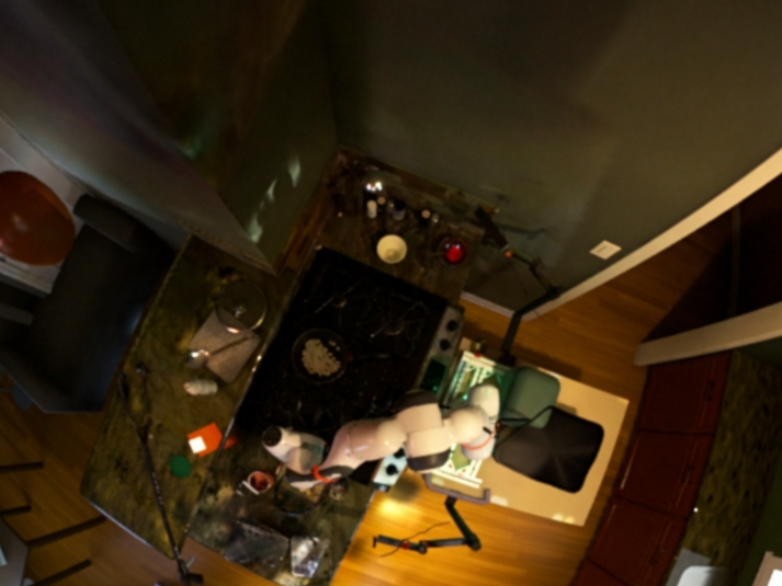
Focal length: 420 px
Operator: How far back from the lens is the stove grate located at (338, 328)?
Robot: Roughly 1.51m from the viewpoint.
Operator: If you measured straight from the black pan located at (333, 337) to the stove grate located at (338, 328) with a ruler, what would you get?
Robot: Close to 0.05m.
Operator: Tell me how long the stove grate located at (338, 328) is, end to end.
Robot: Around 0.45m, longest side.
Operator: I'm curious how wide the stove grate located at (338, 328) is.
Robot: Close to 0.22m.
